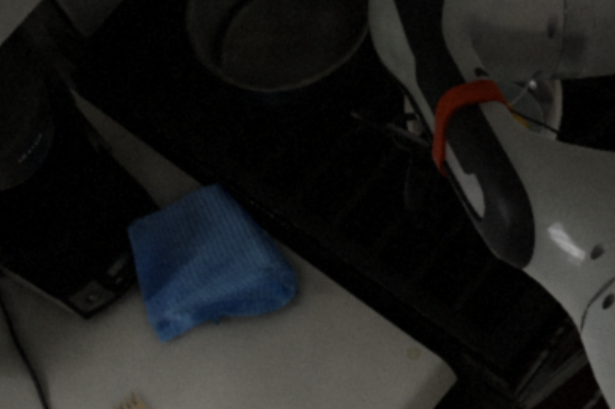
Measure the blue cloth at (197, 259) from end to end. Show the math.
Actual size ~ 14.5 cm
Edge pixels: (137, 277), (270, 239)
Size in pixels = sqrt((270 - 137)**2 + (277 - 239)**2) = 138 px
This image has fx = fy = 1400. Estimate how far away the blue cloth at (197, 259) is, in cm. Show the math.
Depth = focal length * actual size / size in pixels = 1400 * 14.5 / 138 = 147.1 cm
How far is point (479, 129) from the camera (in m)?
0.815
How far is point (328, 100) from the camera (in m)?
1.440
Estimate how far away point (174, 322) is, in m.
1.472
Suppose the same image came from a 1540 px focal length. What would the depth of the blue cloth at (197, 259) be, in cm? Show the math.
Depth = focal length * actual size / size in pixels = 1540 * 14.5 / 138 = 161.8 cm
